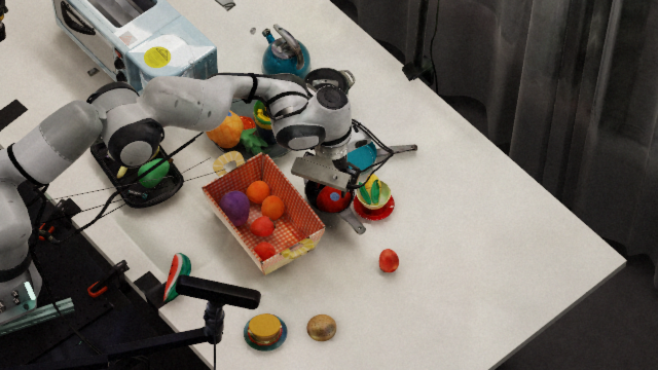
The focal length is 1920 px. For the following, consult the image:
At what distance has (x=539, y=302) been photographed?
174.08 inches

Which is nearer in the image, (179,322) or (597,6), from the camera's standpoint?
(179,322)

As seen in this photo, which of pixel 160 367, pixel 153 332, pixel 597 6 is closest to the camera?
pixel 153 332

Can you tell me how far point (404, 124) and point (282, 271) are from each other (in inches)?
20.55

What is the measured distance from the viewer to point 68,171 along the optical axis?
4.64 metres

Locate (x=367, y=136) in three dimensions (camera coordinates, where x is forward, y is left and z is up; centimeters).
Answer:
(433.7, -8.7, 11.0)

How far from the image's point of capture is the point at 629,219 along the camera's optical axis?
5256mm

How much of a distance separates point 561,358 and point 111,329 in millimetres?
1415

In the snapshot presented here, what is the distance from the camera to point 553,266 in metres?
4.48

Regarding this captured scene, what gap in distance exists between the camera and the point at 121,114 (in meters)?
4.04

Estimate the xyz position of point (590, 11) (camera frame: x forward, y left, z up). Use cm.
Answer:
(478.8, -65.4, 43.3)

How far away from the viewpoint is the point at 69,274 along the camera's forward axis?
4.45 m

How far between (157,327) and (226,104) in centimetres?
131.0

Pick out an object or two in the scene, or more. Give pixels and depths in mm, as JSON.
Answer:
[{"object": "orange ball", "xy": [275, 205], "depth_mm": 4511}, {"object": "plush orange", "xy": [255, 190], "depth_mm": 4541}]

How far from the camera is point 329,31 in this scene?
16.050 feet

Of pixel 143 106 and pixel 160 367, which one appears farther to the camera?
pixel 160 367

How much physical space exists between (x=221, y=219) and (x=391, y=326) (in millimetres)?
480

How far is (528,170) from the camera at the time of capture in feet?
17.49
